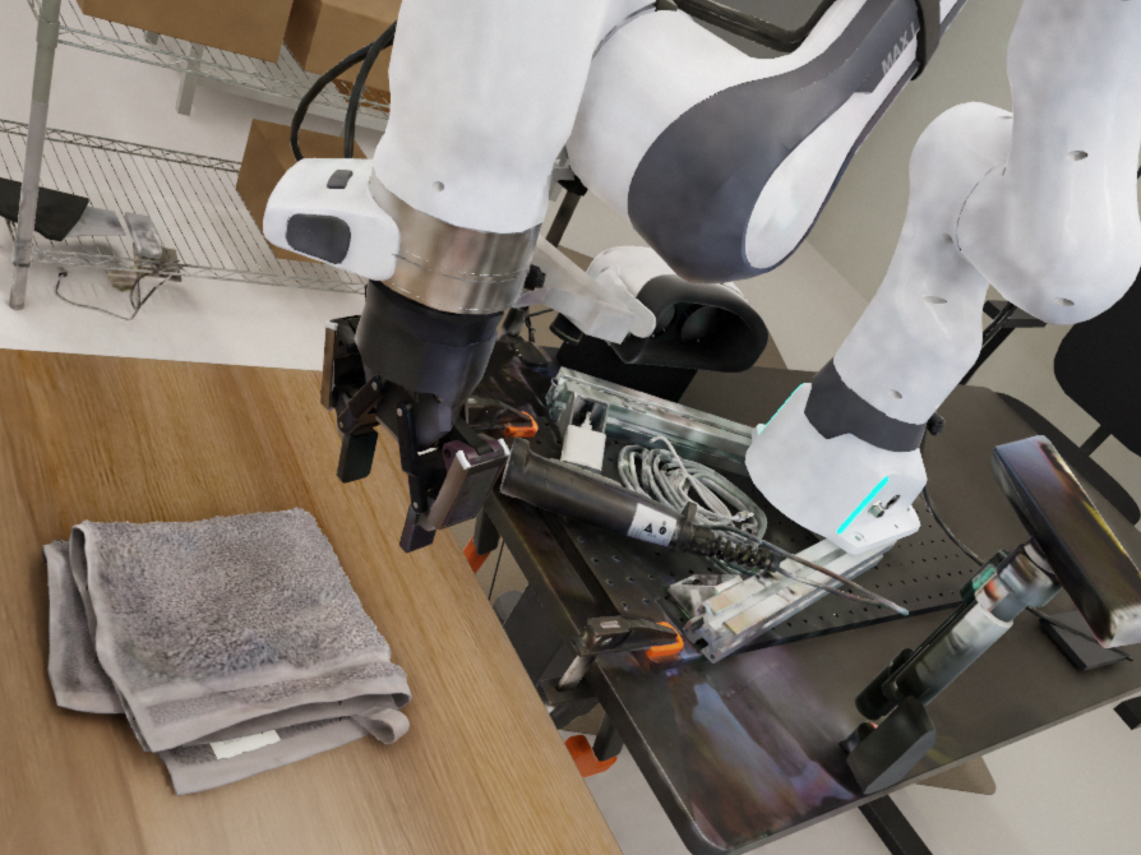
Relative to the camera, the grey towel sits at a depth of 60.2 centimetres.
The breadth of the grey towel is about 19.5 centimetres.
